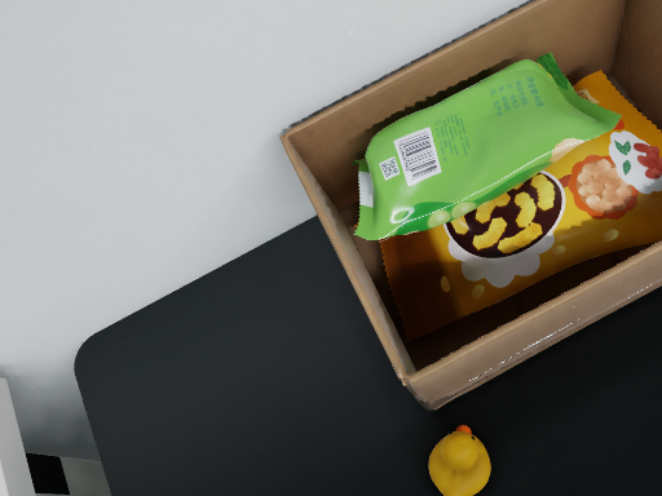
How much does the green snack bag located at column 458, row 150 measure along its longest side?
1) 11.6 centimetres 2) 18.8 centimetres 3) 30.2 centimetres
2
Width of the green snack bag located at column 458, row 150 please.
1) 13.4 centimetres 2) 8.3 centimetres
2
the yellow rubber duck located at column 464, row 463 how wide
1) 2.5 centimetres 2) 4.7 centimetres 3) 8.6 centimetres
2
